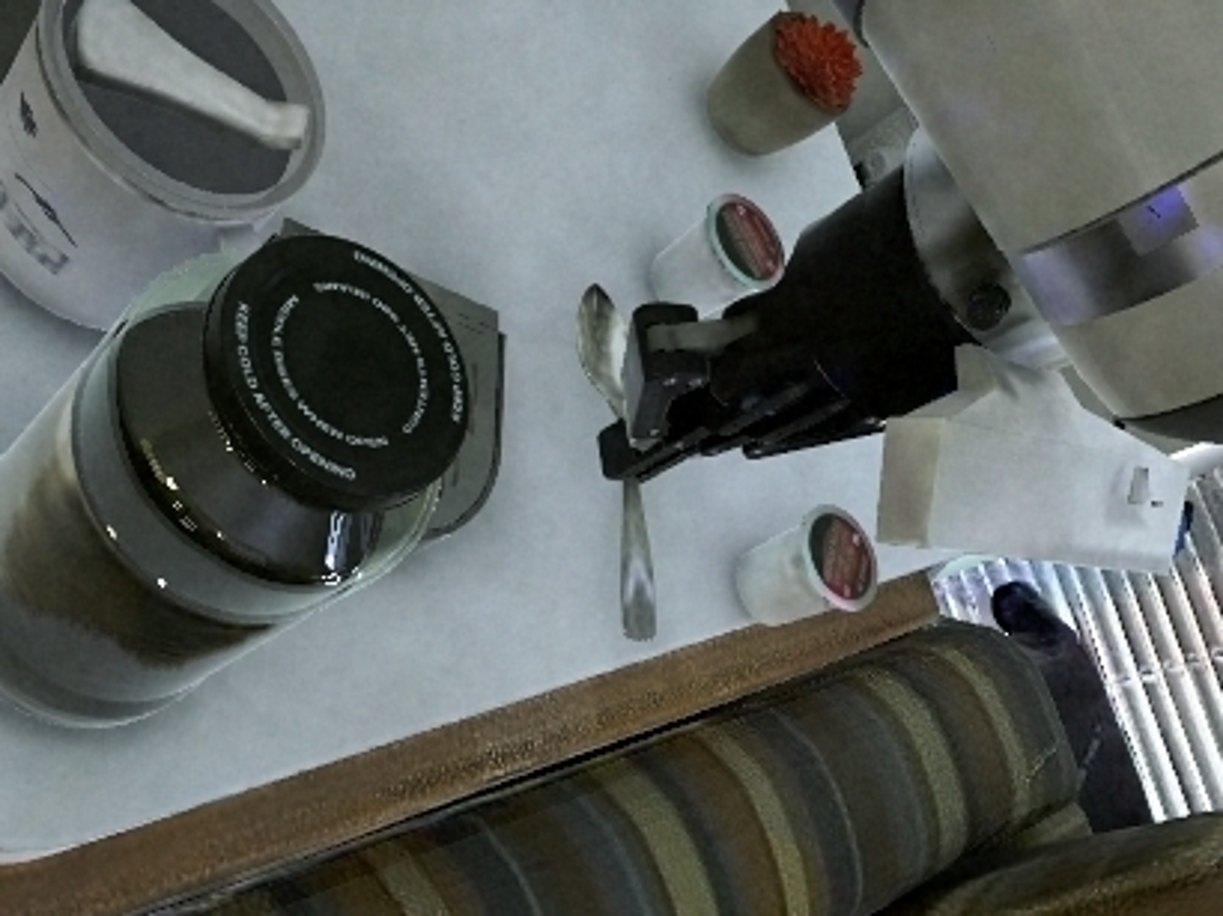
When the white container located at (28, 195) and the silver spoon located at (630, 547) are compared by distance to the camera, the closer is the white container.
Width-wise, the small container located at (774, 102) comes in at 0.078 m.
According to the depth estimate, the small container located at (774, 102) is 0.713 m from the camera.
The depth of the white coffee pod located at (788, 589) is 0.625 m.
